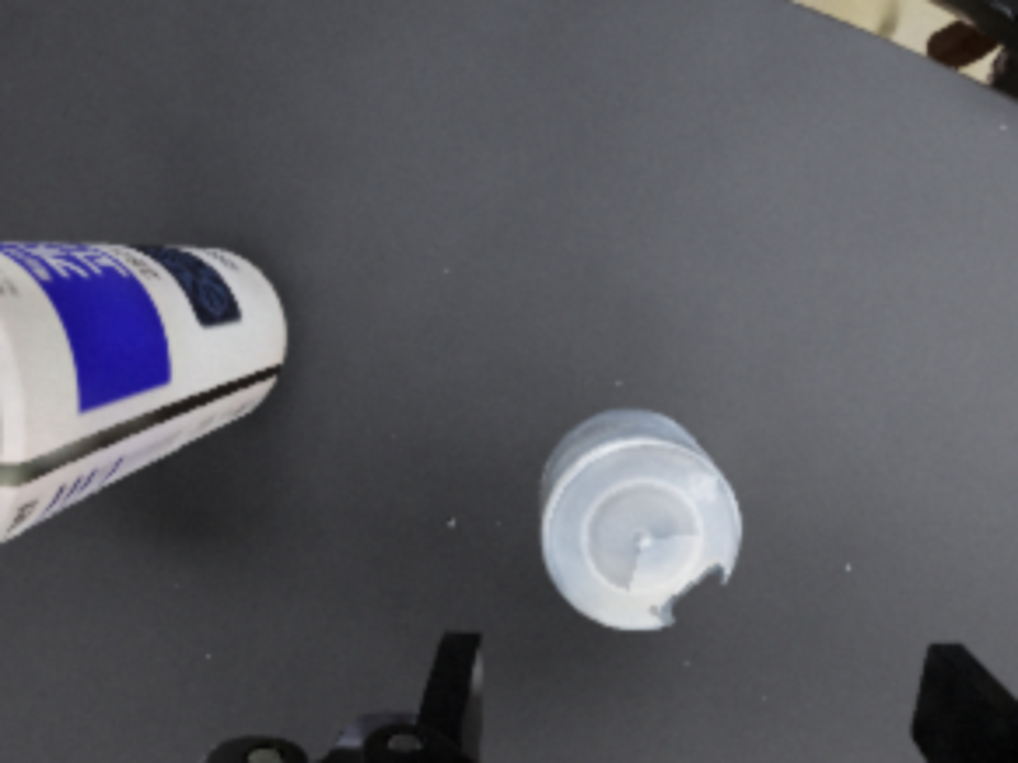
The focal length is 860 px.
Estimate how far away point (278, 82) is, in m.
0.25
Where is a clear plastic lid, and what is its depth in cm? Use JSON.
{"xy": [627, 523], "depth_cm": 24.4}
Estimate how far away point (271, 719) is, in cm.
31.1
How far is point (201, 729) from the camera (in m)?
0.31
